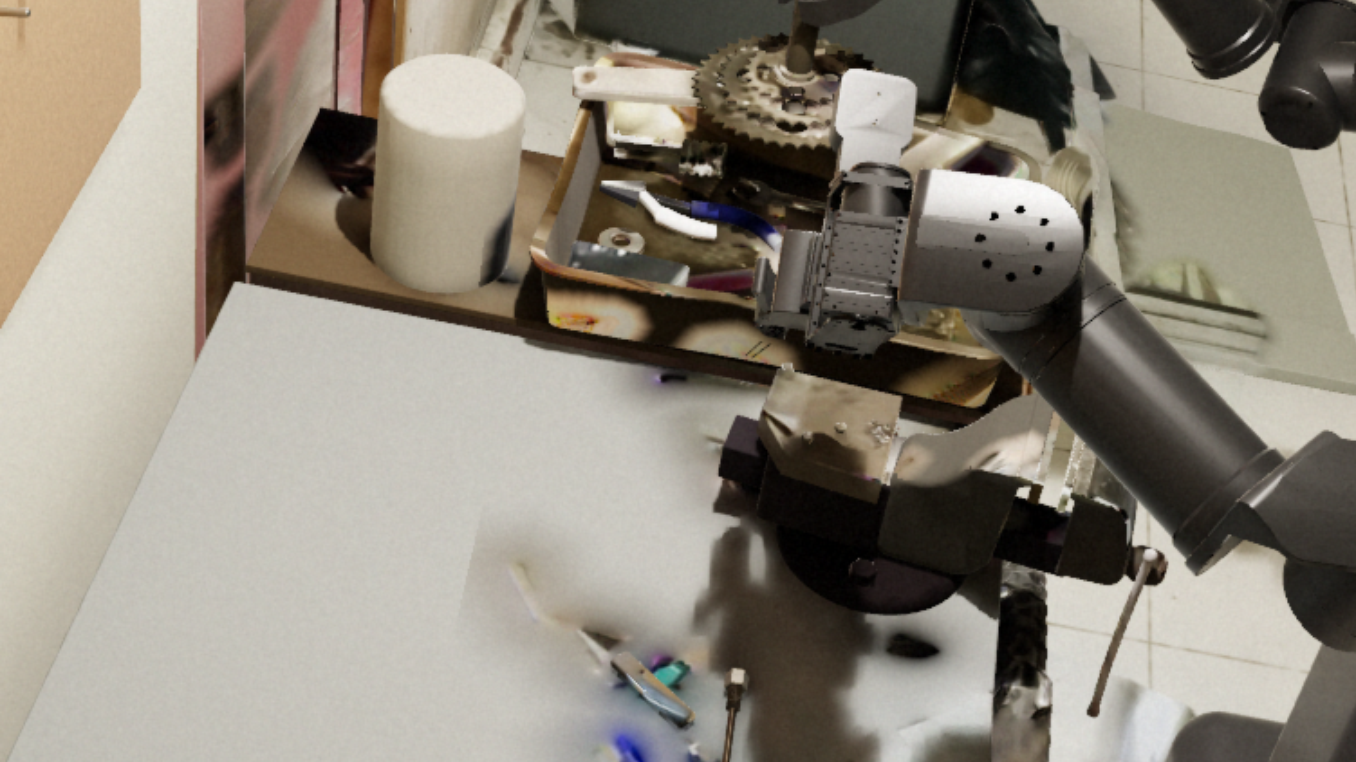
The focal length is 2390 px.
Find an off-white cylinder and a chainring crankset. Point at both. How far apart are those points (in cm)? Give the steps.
Off-white cylinder: at (436, 230), depth ≈ 183.2 cm
Chainring crankset: at (739, 89), depth ≈ 193.9 cm
Difference across the image ≈ 25.4 cm
Depth difference = 193.9 − 183.2 = 10.7 cm
Distance = √(difference across the image² + depth difference²) = √(25.4² + 10.7²) = 27.6 cm
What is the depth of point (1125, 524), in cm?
168.4
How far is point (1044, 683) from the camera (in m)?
1.784
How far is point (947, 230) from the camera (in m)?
1.313
